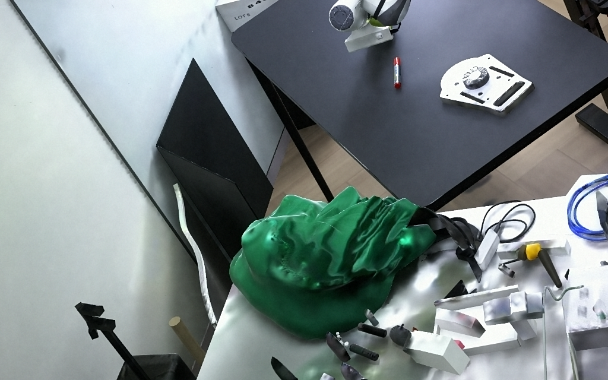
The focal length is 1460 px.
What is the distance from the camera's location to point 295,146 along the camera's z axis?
5446 mm

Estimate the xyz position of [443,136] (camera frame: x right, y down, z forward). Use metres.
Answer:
(0.367, -0.140, 3.835)

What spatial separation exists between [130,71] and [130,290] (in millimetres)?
703

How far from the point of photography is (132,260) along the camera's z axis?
176.67 inches

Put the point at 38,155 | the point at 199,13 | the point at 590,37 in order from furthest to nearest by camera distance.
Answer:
the point at 199,13 > the point at 38,155 > the point at 590,37

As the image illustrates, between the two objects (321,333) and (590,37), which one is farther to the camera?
(590,37)

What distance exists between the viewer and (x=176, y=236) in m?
4.712

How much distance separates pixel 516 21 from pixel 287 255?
1.086m

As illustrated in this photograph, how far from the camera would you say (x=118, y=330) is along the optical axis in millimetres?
4374

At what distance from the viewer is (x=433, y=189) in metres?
3.698

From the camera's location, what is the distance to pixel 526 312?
3.120 meters

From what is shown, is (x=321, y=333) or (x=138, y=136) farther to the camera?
(x=138, y=136)

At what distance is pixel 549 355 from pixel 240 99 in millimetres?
2285

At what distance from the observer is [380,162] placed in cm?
387.1

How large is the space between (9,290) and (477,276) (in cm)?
132.3

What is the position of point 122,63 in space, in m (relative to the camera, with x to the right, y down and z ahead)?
(-0.571, -0.397, 4.590)

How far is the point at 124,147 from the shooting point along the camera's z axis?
4.532 metres
